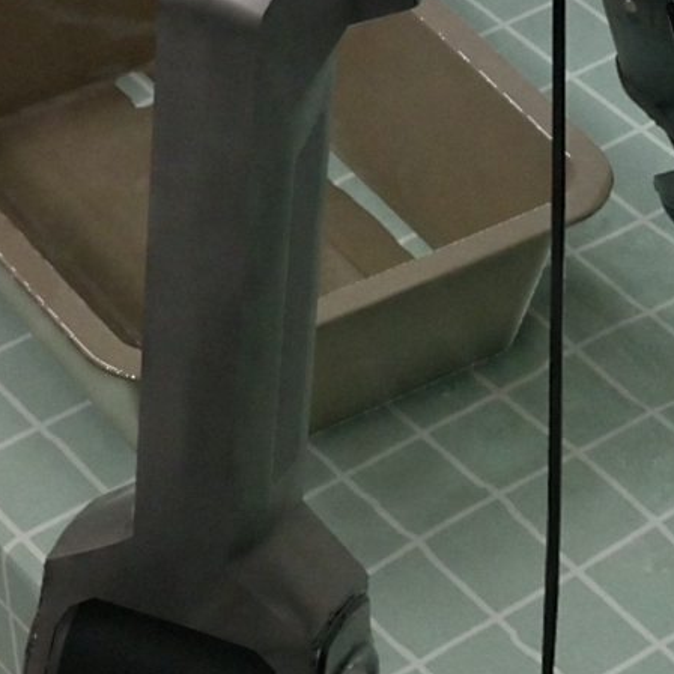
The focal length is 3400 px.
For this image, determine the depth of the spot at [36, 631].
Answer: 103.0 cm
Identify the one closer to the camera: the spot at [522, 619] or the spot at [166, 602].
Answer: the spot at [166, 602]
checking depth order, the spot at [443, 239] or the spot at [146, 373] nearer the camera?
Answer: the spot at [146, 373]
Tell me the distance from the viewpoint to the spot at [279, 155].
Answer: 92.9 cm
If I'm looking through this camera, how far away is the spot at [337, 283]?
Answer: 140.8 cm
What is the Euclidean distance between the spot at [146, 373] and the spot at [166, 602]?
Answer: 7.8 cm
The spot at [337, 283] is how far from the spot at [36, 631]?
Answer: 40.4 cm
